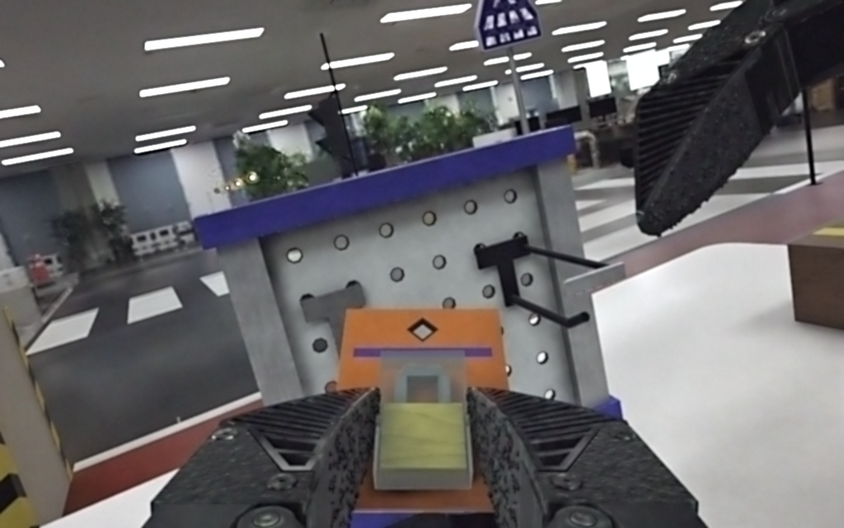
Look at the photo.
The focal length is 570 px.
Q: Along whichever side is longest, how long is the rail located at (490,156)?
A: 20.5 centimetres
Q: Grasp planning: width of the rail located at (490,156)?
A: 1.7 centimetres
